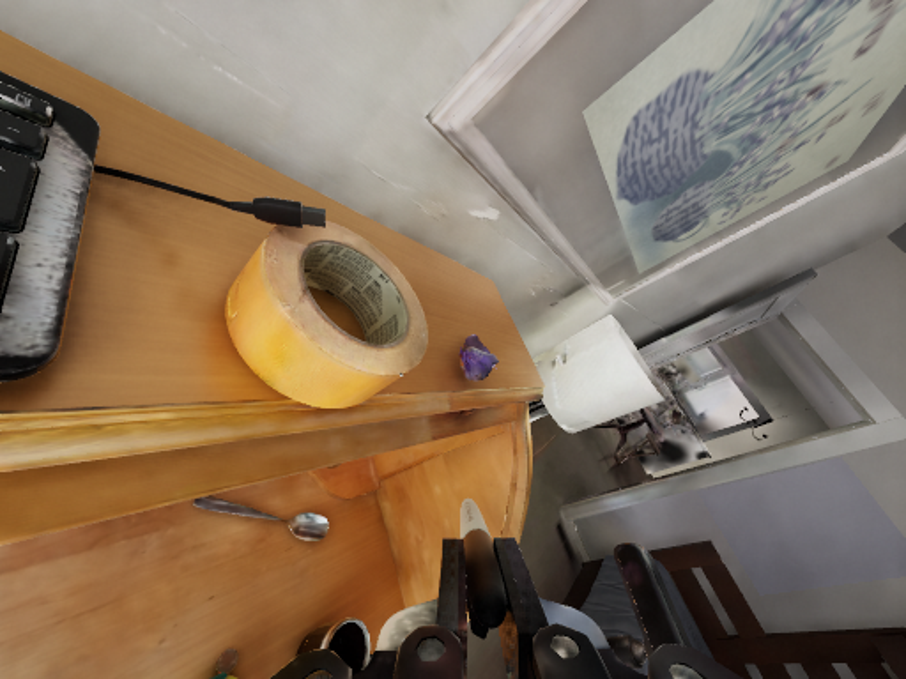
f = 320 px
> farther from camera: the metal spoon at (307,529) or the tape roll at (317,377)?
the metal spoon
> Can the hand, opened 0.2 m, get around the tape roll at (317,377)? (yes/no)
yes
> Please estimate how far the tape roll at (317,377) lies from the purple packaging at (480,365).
0.182 m
